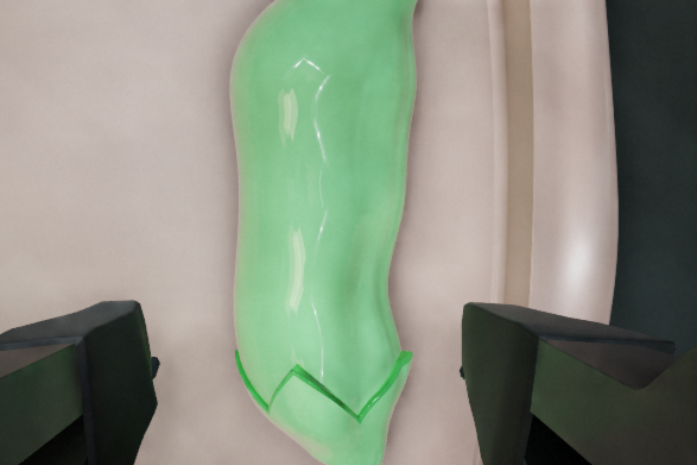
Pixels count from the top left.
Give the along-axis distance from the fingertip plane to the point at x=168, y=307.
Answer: 2.8 cm
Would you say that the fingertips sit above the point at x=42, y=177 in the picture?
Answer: no
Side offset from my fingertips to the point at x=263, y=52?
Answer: left: 0.7 cm
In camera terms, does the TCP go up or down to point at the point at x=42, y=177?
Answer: up
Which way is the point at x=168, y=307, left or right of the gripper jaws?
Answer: left
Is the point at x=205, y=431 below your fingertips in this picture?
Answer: yes
